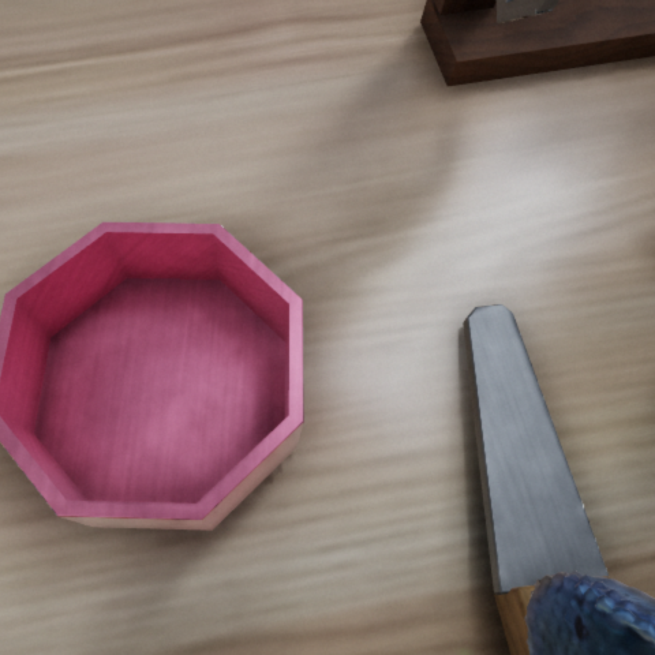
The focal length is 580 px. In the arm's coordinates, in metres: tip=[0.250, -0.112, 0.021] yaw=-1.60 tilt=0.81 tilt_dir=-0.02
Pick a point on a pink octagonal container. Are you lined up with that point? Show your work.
Pink octagonal container: at (206, 381)
Where the gripper would land, going straight down: (245, 568)
Gap right in the image: about -0.009 m
Gap up in the image: about 0.043 m
Image right, in the arm's axes = (cos(yaw), sin(yaw)) = (cos(-1.60), sin(-1.60)) = (-0.029, -1.000)
Image up, in the arm's axes = (-sin(yaw), cos(yaw)) = (1.000, -0.029)
Move = gap right * image right + gap up * image up = -0.009 * (-0.029, -1.000) + 0.043 * (1.000, -0.029) = (0.043, 0.008) m
New position = tip + move = (0.250, -0.112) + (0.043, 0.008) = (0.293, -0.104) m
Distance to move = sqrt(0.043^2 + 0.008^2) = 0.044 m
Lined up (within 0.02 m)? 0.044 >= 0.02, so no
